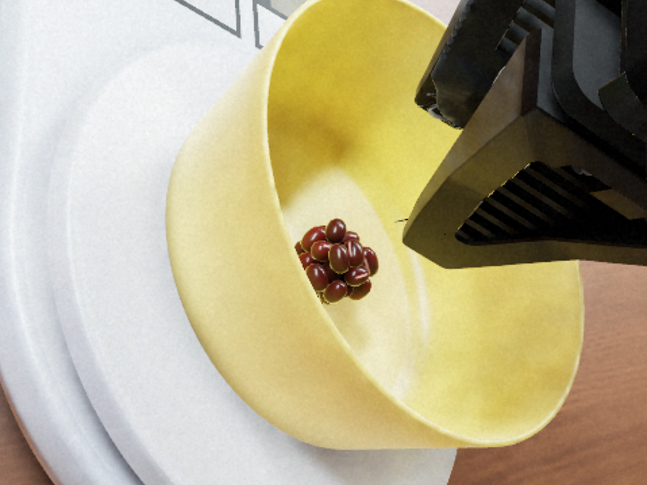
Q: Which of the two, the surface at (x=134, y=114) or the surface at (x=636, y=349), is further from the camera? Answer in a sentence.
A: Of the surface at (x=134, y=114) and the surface at (x=636, y=349), the camera is farther from the surface at (x=636, y=349).
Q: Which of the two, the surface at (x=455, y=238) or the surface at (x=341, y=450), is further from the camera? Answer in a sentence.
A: Of the surface at (x=455, y=238) and the surface at (x=341, y=450), the camera is farther from the surface at (x=341, y=450).
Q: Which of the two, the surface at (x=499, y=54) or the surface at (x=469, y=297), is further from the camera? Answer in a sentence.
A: Of the surface at (x=499, y=54) and the surface at (x=469, y=297), the camera is farther from the surface at (x=469, y=297).
